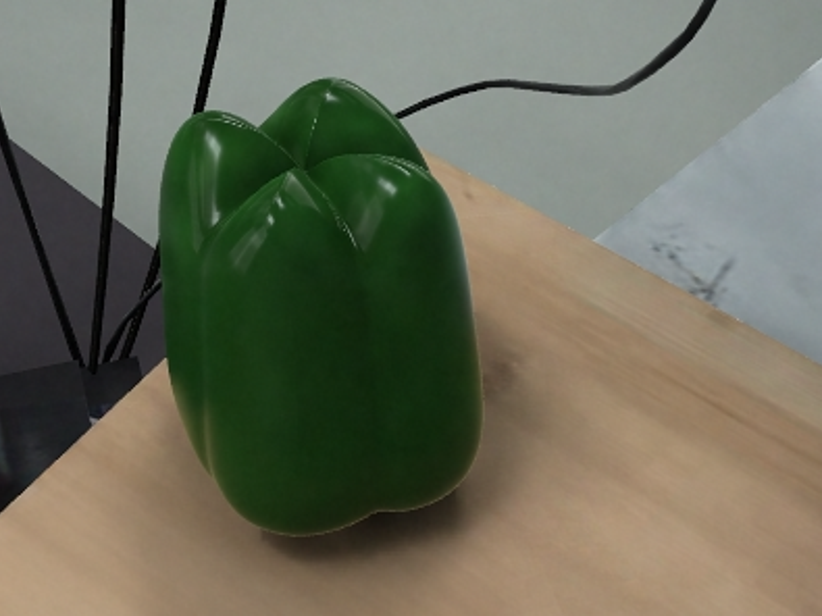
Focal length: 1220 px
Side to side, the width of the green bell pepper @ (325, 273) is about 3 in.
